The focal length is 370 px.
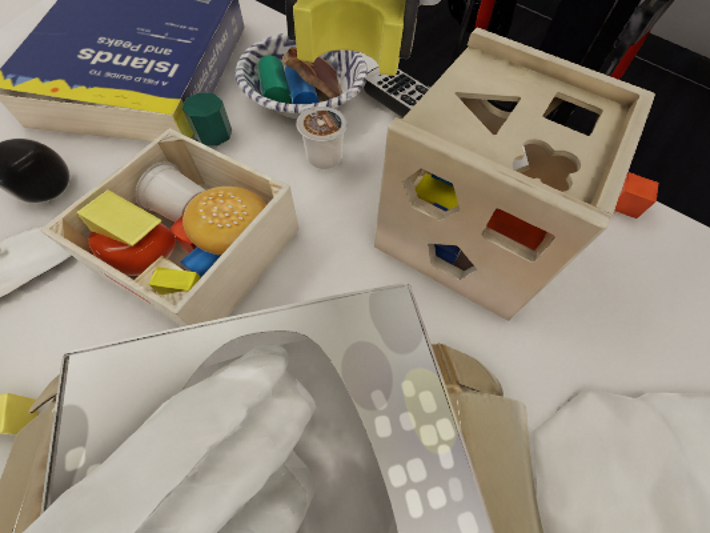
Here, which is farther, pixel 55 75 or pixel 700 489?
pixel 55 75

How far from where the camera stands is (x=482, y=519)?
0.097m

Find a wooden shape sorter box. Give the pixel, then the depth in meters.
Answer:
(509,276), 0.270 meters

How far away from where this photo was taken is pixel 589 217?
0.196 meters

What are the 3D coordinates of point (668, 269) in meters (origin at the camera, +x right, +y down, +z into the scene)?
(0.304, 0.003, 0.344)

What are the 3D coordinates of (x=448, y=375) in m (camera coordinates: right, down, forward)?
(0.064, 0.074, 0.248)

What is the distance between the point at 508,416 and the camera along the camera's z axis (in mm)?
231

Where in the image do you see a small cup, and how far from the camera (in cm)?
[319,140], 35.7 cm

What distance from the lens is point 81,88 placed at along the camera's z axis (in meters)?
0.385

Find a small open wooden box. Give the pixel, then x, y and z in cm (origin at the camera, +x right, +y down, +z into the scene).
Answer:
(245,256), at (-8.6, -0.8, 29.5)

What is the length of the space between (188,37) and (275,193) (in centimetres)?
27.8

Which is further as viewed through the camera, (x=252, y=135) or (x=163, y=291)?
(x=252, y=135)

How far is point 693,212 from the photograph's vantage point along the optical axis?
133.8 cm

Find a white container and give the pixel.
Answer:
[149,195]

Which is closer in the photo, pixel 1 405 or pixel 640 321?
pixel 1 405

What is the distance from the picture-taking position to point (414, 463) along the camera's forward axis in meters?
0.103

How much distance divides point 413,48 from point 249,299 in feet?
6.234

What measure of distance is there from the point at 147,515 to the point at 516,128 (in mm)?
269

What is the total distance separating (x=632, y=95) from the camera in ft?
0.827

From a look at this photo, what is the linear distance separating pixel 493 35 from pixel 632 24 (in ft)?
0.793

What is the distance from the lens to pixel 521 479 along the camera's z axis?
0.217 metres
